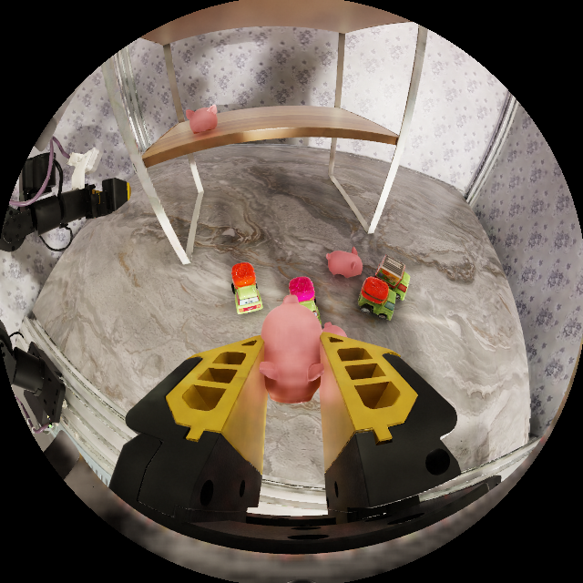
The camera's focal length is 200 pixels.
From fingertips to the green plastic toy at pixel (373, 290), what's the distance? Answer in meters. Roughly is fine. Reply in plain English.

Close to 0.14 meters.

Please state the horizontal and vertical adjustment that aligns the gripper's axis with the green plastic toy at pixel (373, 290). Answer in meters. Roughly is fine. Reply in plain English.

It's 0.09 meters to the right and 0.03 meters down in the gripper's frame.

